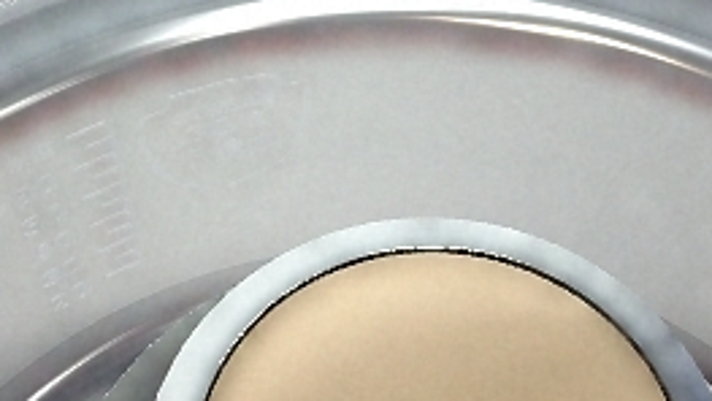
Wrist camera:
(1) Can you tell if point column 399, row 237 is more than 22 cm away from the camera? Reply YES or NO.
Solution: NO
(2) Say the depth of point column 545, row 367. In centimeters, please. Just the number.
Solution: 10.3
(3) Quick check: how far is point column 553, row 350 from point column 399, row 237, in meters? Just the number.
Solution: 0.016
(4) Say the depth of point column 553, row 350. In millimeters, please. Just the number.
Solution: 104
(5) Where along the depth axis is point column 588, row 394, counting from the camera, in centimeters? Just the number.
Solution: 10.2
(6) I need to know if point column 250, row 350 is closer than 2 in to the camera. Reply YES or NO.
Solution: NO
